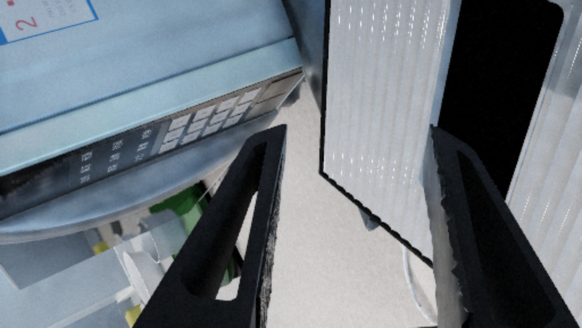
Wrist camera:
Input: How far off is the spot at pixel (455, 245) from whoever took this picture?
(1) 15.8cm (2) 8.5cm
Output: (2)
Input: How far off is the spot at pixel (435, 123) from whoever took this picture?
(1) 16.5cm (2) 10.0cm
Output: (1)
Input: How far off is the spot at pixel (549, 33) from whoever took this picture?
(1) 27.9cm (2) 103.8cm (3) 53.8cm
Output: (1)
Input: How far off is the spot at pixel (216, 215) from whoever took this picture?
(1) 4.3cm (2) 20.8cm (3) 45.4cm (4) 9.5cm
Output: (4)
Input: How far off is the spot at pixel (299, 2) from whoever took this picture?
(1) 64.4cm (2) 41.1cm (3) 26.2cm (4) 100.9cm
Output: (2)
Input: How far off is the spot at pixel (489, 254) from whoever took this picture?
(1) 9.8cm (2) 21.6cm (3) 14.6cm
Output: (1)
